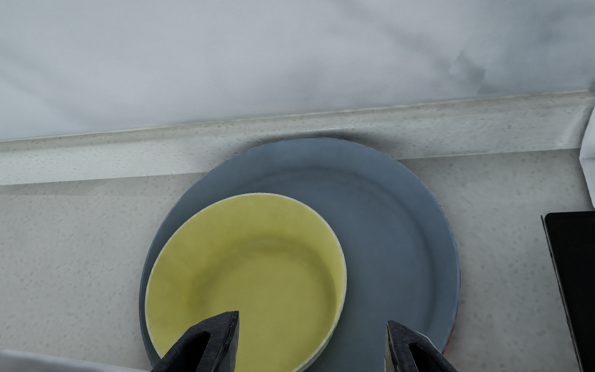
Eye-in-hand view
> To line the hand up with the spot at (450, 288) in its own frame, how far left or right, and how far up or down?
87 mm to the right; 75 mm down
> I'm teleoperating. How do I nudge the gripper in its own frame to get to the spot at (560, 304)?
158 mm to the right; 92 mm down; 175 mm forward
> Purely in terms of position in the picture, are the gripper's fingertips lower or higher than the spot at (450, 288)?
lower
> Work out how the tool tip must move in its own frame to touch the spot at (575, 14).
157 mm to the right; 74 mm up; 204 mm forward
